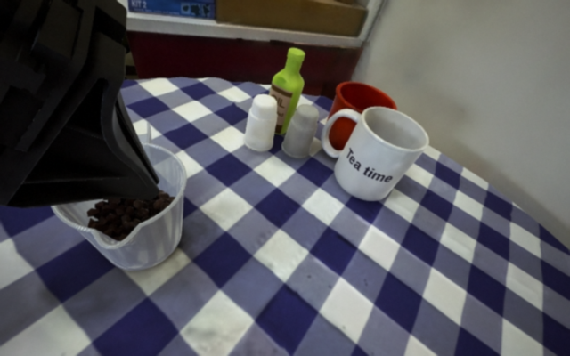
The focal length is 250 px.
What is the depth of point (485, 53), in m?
0.532
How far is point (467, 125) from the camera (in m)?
0.584
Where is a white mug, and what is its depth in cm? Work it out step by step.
Pixel: (366, 154)
Edges: (332, 115), (403, 175)
Apparent span = sqrt((403 - 332)^2 + (175 - 115)^2) = 93 px
True span ≈ 11.6 cm
Depth = focal length * true span / apparent span = 250 * 11.6 / 93 = 31.2 cm
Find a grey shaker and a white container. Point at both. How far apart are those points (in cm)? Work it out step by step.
Grey shaker: pixel (294, 136), depth ≈ 33.9 cm
White container: pixel (264, 107), depth ≈ 30.9 cm
Difference in the image plane ≈ 5.0 cm
Depth difference = 33.9 - 30.9 = 3.0 cm
Total distance = sqrt(difference in the image plane^2 + depth difference^2) = sqrt(5.0^2 + 3.0^2) = 5.8 cm
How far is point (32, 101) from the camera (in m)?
0.083
